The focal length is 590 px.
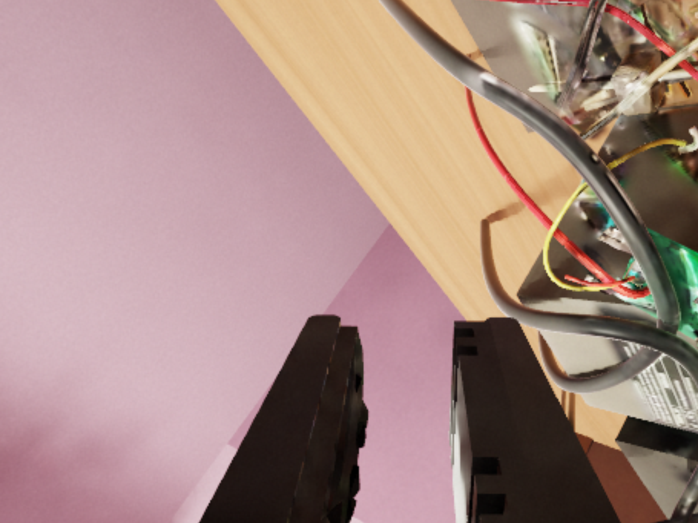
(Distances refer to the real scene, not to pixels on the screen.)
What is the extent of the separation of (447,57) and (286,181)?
826 mm

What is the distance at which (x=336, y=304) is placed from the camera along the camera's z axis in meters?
1.135

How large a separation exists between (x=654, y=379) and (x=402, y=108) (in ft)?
0.912

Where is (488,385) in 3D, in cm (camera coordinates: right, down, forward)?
(1.3, 1.1, 5.3)

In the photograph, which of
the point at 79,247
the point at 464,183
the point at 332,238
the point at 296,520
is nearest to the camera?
the point at 296,520

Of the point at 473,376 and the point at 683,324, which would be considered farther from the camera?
the point at 683,324

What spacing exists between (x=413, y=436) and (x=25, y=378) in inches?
20.28

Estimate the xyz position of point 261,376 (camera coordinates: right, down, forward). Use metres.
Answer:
(-0.151, 0.205, 1.052)

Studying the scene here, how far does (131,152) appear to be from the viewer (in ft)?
2.754

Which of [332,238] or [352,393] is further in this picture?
[332,238]

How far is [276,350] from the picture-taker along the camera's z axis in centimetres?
106.8

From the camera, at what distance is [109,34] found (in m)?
0.802

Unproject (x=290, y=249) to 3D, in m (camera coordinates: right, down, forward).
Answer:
(-0.098, -0.018, 1.056)

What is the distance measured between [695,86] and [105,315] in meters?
0.761

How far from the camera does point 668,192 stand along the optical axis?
0.278 metres

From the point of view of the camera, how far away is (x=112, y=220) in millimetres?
834

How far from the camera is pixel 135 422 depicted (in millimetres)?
897

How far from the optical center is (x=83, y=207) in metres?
0.806

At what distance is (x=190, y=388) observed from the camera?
95.5 centimetres

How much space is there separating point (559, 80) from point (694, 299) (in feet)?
0.598

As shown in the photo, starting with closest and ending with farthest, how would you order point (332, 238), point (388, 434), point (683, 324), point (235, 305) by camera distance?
point (683, 324) < point (388, 434) < point (235, 305) < point (332, 238)

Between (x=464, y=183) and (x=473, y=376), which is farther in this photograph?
(x=464, y=183)

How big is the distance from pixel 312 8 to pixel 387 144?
11.9cm
